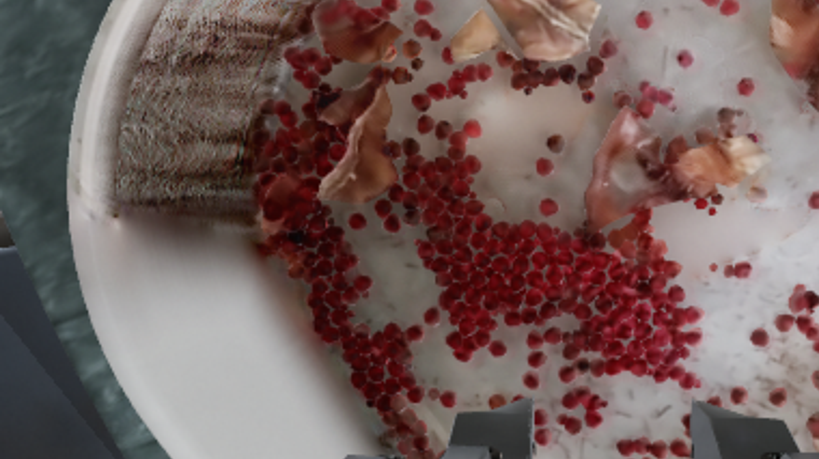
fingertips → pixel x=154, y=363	93 millimetres.
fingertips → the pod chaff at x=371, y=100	108 millimetres.
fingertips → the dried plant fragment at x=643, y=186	78 millimetres.
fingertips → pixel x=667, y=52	103 millimetres.
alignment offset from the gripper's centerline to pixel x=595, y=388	1 millimetre left, then 19 millimetres down.
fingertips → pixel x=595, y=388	77 millimetres.
